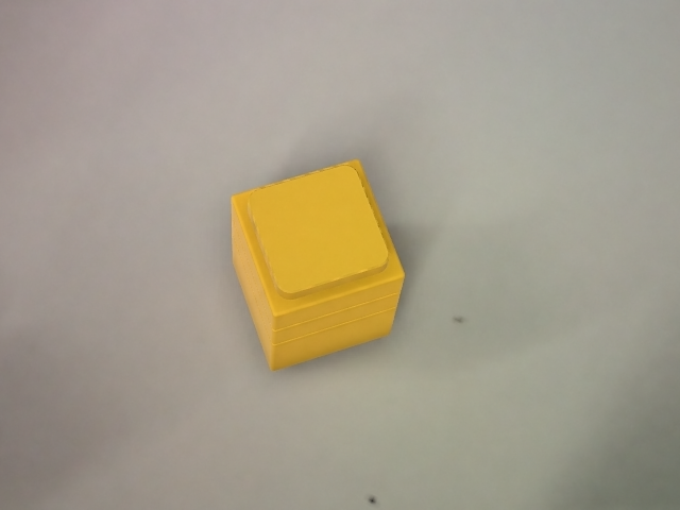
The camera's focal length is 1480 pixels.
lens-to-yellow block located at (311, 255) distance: 33.2 cm
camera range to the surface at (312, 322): 34.3 cm
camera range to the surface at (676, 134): 39.9 cm
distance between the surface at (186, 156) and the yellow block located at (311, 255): 7.0 cm
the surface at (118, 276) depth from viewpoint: 37.3 cm
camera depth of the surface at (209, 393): 36.3 cm
